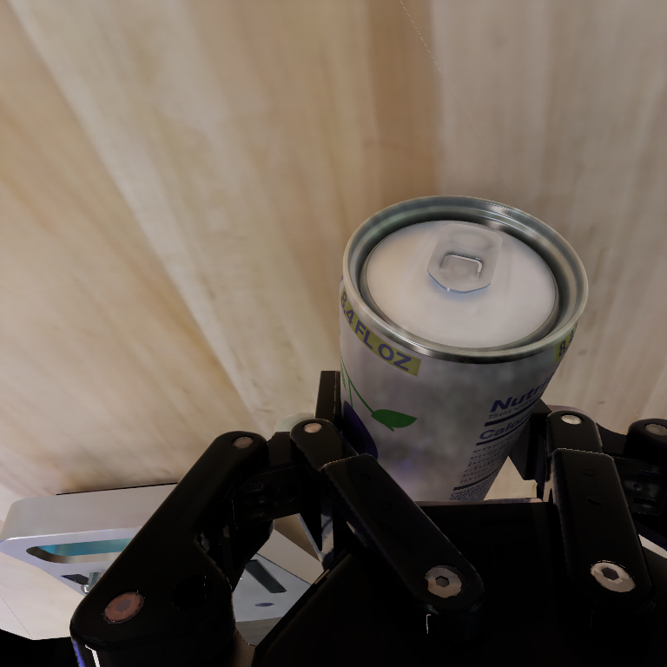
1. How far does the can near [452, 366] lie from the point of view of this shot, in meters? Roughly is fine. Format: JSON
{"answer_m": 0.09}
2. Estimate the distance between the camera and point [141, 97]. (Unit: meters) Roughly is fine. Format: JSON
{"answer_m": 0.13}
3. Checking: how far is the can near [452, 366] from point [141, 97], in meters? Roughly is fine. Format: JSON
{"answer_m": 0.11}
4. Is it point [532, 106] or point [43, 358] that's farther from the camera? Format: JSON
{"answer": "point [43, 358]"}
